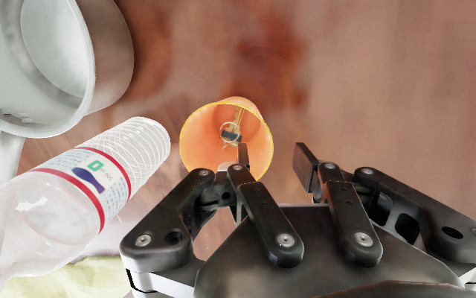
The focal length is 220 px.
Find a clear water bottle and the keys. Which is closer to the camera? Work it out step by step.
Clear water bottle: at (62, 224), depth ≈ 12.4 cm
Keys: at (233, 130), depth ≈ 23.9 cm
Comparison: 12.4 < 23.9
Answer: clear water bottle
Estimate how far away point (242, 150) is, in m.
0.15
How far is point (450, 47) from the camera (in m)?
0.20
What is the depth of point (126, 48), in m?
0.21
